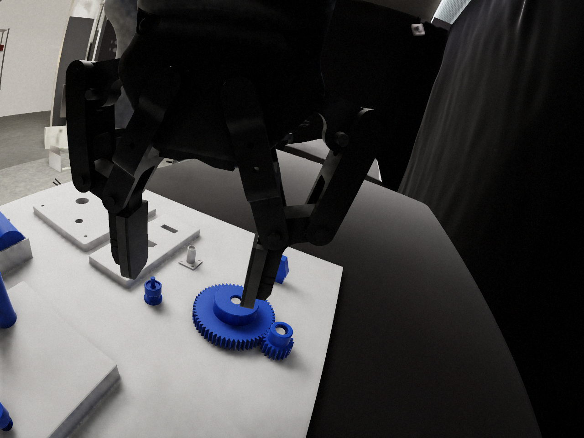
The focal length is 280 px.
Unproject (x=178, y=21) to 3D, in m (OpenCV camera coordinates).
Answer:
(-0.040, -0.070, 0.076)

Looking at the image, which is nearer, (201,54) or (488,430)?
(201,54)

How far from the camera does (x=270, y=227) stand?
0.368 ft

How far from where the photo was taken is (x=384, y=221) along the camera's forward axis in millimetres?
547

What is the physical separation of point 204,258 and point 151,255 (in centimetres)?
5.3

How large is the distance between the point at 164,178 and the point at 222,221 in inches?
6.59

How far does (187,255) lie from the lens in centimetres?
24.1

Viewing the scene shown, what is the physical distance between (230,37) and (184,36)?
0.018m

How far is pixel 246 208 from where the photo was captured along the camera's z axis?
0.415 m

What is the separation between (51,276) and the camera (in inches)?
6.50

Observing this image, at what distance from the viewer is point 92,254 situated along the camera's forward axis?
197mm

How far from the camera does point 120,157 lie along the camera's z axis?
0.305ft

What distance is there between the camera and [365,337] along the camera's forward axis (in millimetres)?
229

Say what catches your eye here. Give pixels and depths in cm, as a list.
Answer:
- small blue gear (279, 350): 17.5 cm
- small blue stepped cylinder (153, 294): 18.2 cm

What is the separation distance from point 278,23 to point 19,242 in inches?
9.76

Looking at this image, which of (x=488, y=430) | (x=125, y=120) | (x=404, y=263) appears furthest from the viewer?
(x=125, y=120)

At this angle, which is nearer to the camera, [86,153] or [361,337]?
[86,153]

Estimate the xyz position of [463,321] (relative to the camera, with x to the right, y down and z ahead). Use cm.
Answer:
(21.1, 12.7, 28.6)
